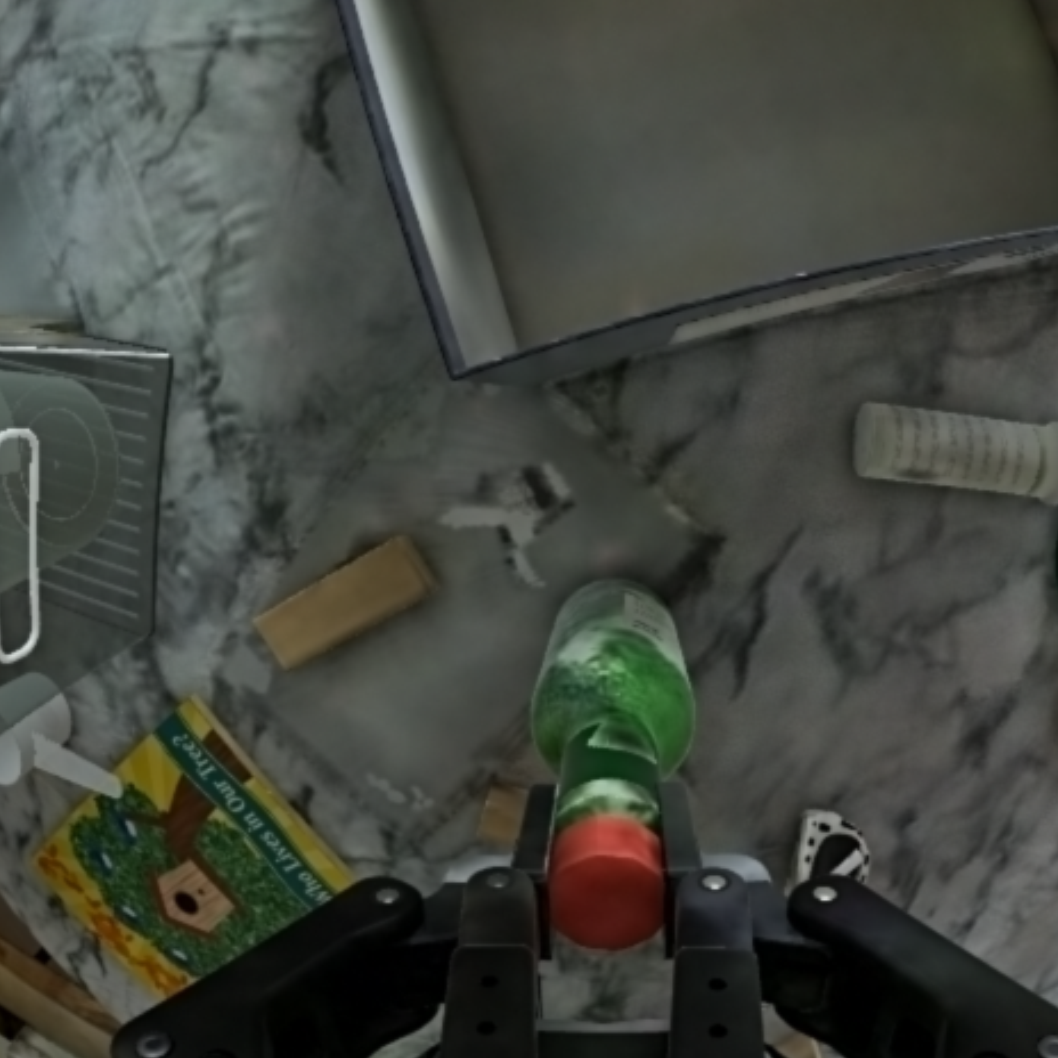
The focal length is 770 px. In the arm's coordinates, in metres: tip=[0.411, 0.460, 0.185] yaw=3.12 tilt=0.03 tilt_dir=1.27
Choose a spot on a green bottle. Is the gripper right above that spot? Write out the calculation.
Green bottle: pixel (619, 694)
Spot straight below the gripper: (615, 629)
Gap right in the image ~ 0.002 m
Gap up in the image ~ 0.016 m, ignoring height (the point only appears below the landing spot because of the viewpoint)
Image right, in the arm's axes = (cos(yaw), sin(yaw)) = (cos(3.12), sin(3.12)) = (-1.000, 0.022)
Image up, in the arm's axes = (-sin(yaw), cos(yaw)) = (-0.022, -1.000)
Move = gap right * image right + gap up * image up = 0.002 * (-1.000, 0.022) + 0.016 * (-0.022, -1.000) = (-0.002, -0.016) m
New position = tip + move = (0.411, 0.460) + (-0.002, -0.016) = (0.409, 0.444) m
Length of the move = sqrt((-0.002)**2 + (-0.016)**2) = 0.016 m
Lined up (within 0.02 m)? 0.016 < 0.02, so yes
